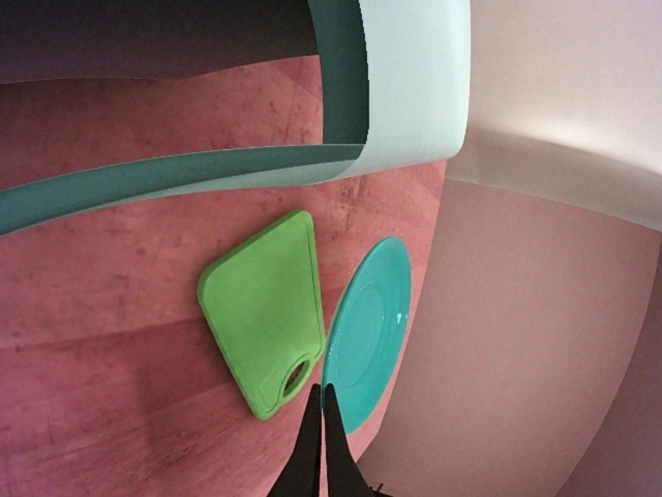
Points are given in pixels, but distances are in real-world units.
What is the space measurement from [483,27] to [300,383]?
890 mm

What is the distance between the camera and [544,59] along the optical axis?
601 millimetres

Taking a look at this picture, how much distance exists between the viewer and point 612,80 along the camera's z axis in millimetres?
513

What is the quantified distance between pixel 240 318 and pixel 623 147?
1.56 m

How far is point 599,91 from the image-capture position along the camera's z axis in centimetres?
60.0

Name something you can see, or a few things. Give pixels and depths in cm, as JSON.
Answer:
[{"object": "blue plate", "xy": [357, 383], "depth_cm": 14.5}, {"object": "green cutting board", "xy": [282, 303], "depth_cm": 18.4}]

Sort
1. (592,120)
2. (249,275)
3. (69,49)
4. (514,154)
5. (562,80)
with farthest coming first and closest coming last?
(514,154)
(592,120)
(562,80)
(249,275)
(69,49)

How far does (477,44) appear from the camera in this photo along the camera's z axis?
66.6 centimetres

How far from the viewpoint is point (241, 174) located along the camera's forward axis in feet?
0.08

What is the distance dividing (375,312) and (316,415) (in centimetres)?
7.5

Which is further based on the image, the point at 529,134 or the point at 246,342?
the point at 529,134

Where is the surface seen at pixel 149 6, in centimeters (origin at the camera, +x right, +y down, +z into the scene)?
(-2.2, -2.9, 2.3)

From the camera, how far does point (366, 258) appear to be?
0.366 ft

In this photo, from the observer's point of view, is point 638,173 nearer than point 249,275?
No

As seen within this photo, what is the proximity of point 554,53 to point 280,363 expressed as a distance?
969mm

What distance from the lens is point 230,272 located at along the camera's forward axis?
140 millimetres

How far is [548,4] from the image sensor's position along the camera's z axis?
0.40m

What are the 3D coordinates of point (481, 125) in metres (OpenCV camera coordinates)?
(0.726, -0.591, 1.257)
